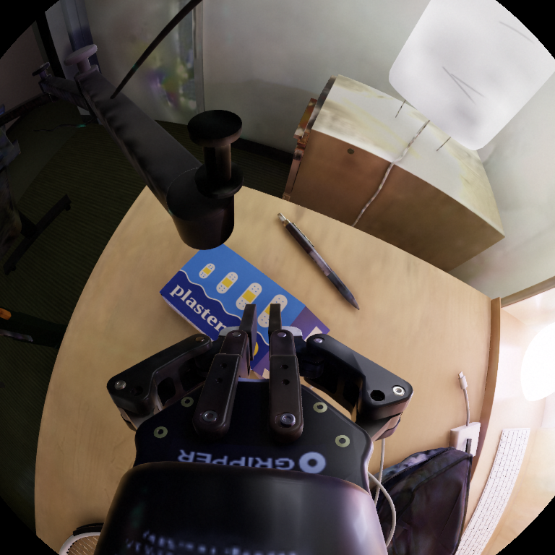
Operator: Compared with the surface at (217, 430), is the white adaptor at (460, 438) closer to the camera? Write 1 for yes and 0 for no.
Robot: 0
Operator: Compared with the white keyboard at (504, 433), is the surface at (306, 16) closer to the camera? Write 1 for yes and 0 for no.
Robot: 0
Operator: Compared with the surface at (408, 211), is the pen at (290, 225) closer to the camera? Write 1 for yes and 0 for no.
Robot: 1
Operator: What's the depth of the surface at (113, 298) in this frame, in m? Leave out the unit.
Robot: 0.219
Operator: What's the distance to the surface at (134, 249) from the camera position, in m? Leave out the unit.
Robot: 0.241
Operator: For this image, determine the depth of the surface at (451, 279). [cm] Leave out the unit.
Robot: 29.4
